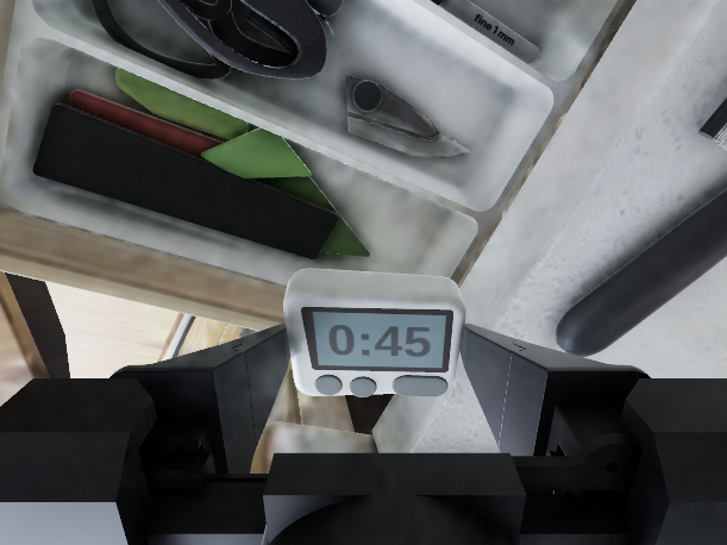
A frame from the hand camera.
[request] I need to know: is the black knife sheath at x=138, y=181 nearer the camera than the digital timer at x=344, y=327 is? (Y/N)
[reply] N
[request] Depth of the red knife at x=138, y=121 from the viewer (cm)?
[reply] 25.7 cm
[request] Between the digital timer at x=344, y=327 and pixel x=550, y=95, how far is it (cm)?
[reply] 21.1 cm
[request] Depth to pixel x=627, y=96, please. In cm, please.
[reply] 17.3 cm
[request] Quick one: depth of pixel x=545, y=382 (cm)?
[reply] 11.4 cm
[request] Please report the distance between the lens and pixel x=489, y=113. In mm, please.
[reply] 314 mm
